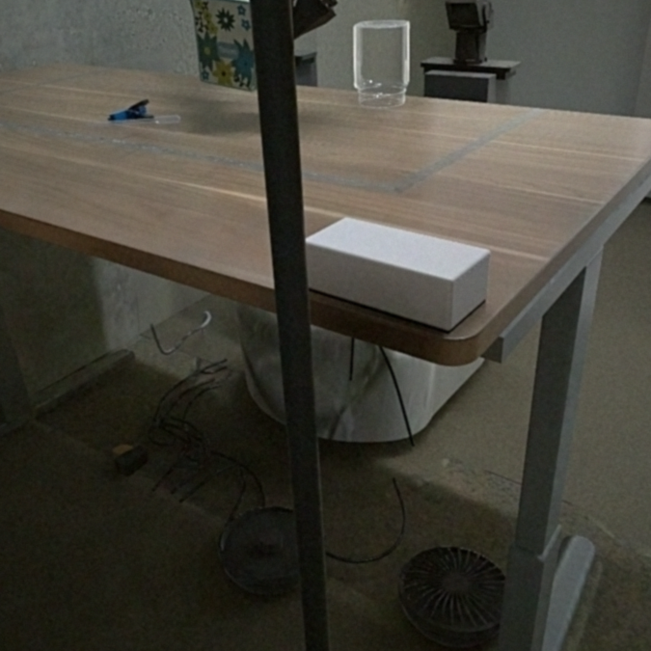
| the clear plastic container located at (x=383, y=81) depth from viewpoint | 1.14 meters |
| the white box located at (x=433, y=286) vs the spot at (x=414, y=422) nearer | the white box located at (x=433, y=286) |
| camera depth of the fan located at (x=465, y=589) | 1.27 meters |
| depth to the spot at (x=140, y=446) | 1.72 meters |
